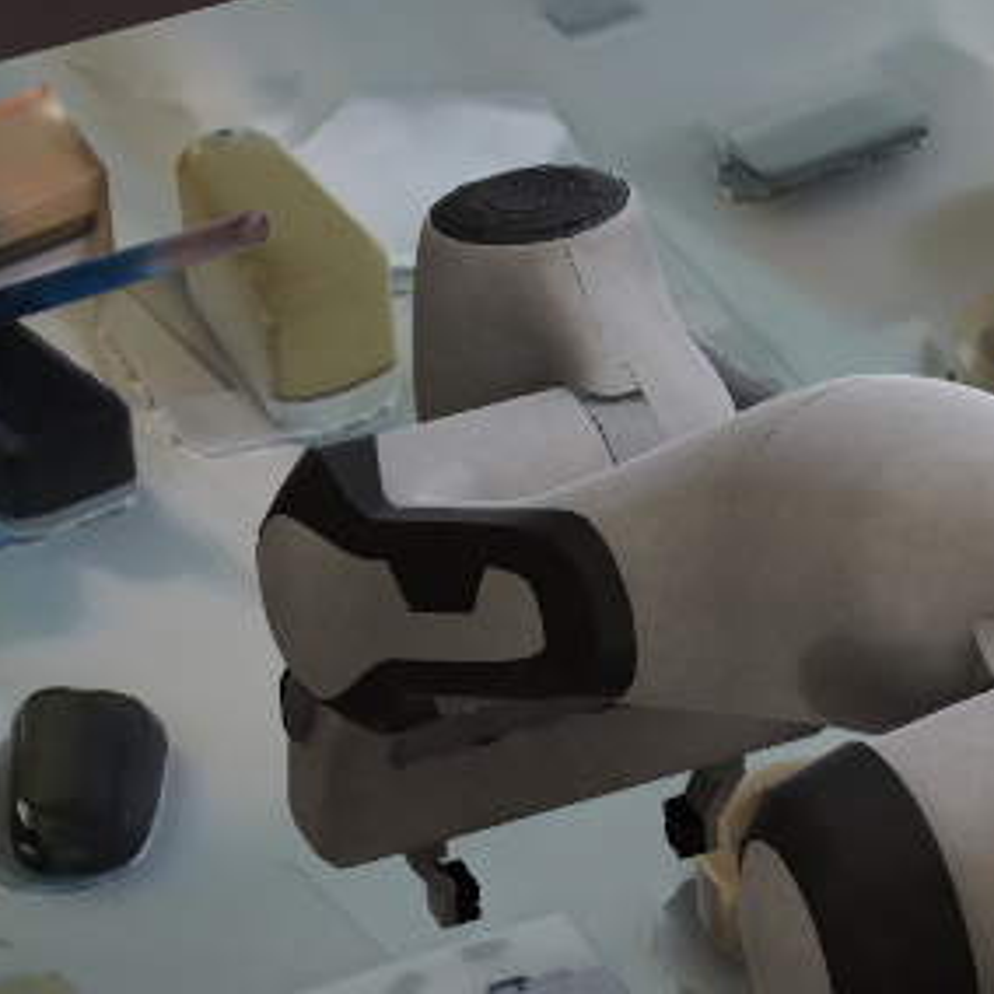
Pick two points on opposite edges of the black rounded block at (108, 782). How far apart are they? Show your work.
True span ≈ 6.7 cm
Edge pixels: (7, 782), (164, 782)
Span in pixels = 164 - 7 = 157 px
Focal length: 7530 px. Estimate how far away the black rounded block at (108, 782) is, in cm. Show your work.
Depth = focal length × true span / span in pixels = 7530 × 6.7 / 157 = 321.3 cm
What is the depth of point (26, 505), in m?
3.402
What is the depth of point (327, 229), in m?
3.462
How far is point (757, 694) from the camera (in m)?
2.307
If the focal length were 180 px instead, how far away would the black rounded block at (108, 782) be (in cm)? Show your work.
Depth = focal length × true span / span in pixels = 180 × 6.7 / 157 = 7.7 cm
